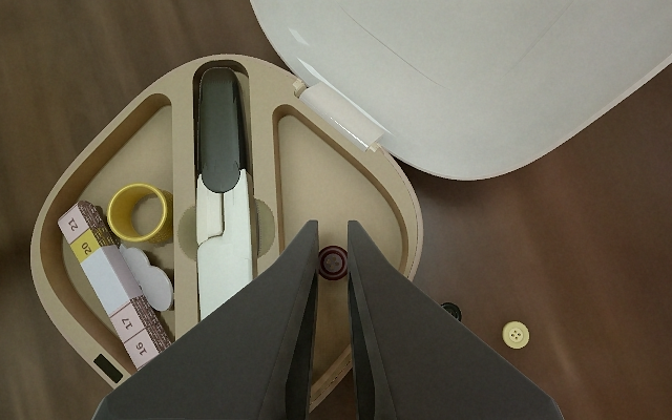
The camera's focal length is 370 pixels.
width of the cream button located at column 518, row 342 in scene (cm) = 1
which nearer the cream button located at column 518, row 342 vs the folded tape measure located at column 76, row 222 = folded tape measure
